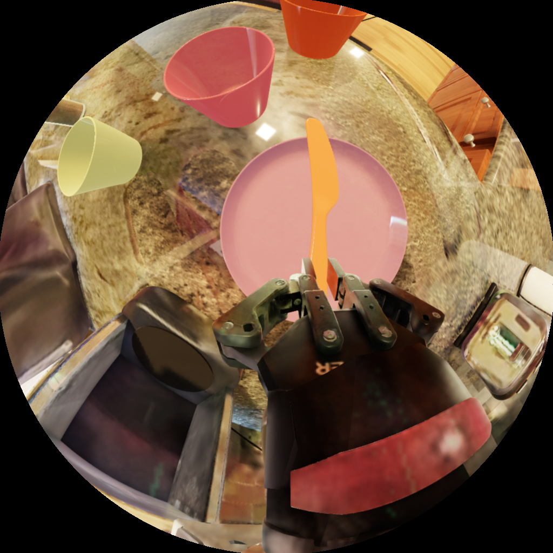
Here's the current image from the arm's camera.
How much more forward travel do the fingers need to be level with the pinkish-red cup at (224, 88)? approximately 3.9 centimeters
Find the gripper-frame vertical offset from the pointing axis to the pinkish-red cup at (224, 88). 18.4 centimeters up
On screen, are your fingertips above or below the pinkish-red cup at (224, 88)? below
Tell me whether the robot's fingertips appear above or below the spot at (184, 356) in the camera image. above
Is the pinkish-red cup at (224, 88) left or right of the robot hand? left
